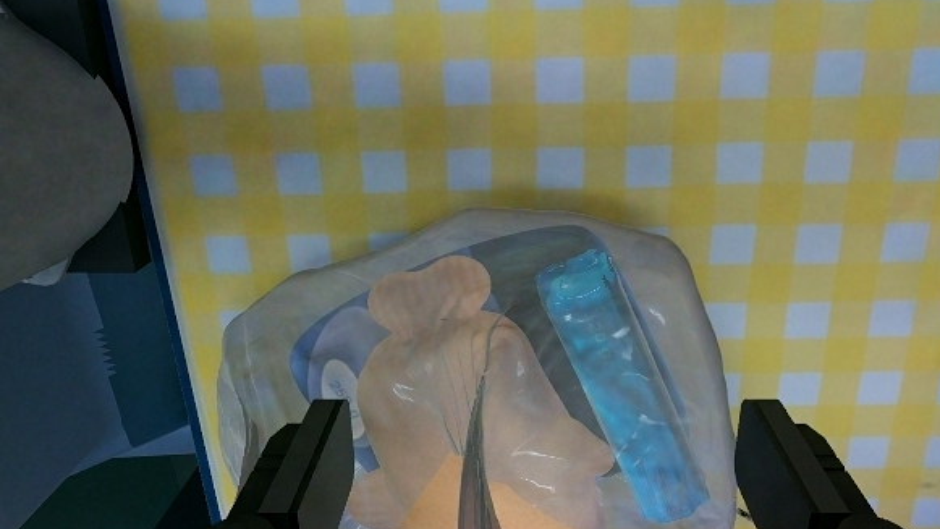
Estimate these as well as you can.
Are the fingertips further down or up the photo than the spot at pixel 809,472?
up
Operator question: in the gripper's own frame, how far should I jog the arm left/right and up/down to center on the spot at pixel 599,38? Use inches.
1.6 in right, 2.5 in up
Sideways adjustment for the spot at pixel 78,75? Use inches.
10.2 in left
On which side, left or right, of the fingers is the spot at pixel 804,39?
right
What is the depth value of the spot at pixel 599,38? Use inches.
16.2 in
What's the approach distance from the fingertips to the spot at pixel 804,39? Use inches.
11.2 in
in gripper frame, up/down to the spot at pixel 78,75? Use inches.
1.7 in up
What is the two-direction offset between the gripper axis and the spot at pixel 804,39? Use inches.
6.3 in right, 2.5 in up
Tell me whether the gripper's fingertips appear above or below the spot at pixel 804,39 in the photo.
below
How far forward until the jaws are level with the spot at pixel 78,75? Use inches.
10.8 in
